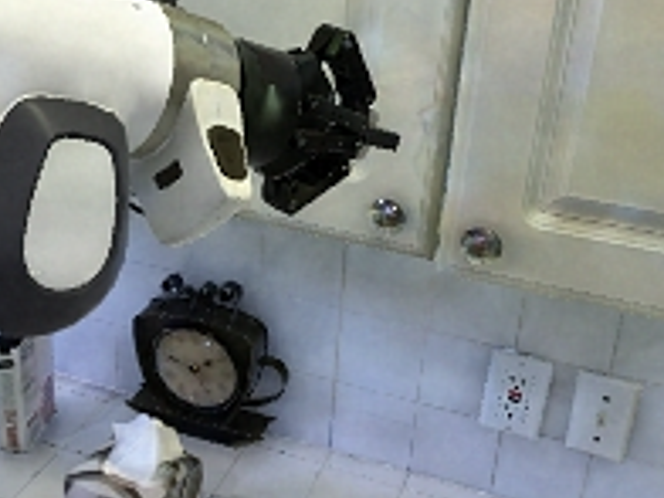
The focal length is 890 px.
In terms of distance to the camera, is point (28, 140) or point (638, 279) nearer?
point (28, 140)

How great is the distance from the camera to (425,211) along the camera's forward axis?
72.1 cm

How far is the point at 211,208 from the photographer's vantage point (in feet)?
1.514

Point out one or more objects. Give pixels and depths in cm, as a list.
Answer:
- sugar carton (25, 377): 116.6 cm

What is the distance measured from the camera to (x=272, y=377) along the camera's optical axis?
123.8 centimetres

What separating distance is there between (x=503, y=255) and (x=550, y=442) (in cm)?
50.9

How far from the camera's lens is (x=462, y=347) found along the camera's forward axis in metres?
1.121

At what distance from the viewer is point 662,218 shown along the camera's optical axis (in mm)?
656

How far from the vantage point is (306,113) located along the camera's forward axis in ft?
1.851

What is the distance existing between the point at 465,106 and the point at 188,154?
272 millimetres

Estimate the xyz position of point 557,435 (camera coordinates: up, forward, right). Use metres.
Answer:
(-0.226, 1.127, 0.276)

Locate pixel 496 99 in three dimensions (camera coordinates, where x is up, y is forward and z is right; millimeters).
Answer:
(111, 651, 119)

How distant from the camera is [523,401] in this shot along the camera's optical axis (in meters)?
1.115

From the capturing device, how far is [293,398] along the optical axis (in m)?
1.241

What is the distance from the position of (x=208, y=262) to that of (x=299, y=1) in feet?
1.878

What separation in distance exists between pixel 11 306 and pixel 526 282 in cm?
42.7
